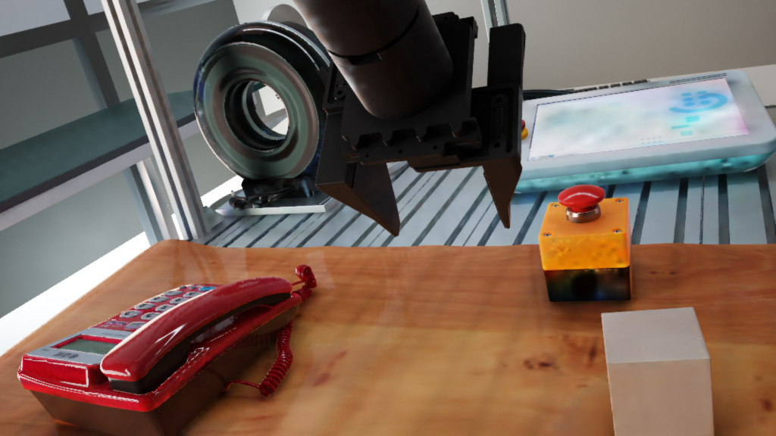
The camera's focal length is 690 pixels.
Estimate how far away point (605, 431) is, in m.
0.456
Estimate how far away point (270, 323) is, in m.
0.638
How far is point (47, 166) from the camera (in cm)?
169.6
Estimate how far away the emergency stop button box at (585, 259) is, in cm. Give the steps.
Actual size ≈ 10.1 cm
Edges: (584, 184), (586, 301)
Size in the image = √((586 - 584)² + (301 - 184)²) = 117 px
Distance from the camera = focal length × actual size / size in the image = 690 × 10.1 / 117 = 59.6 cm
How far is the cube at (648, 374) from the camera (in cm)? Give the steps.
Actual size ≈ 5.9 cm
Edges: (608, 377), (711, 370)
Size in the image = √((711 - 608)² + (377 - 370)²) = 103 px
Distance from the camera = focal length × actual size / size in the image = 690 × 5.9 / 103 = 39.5 cm
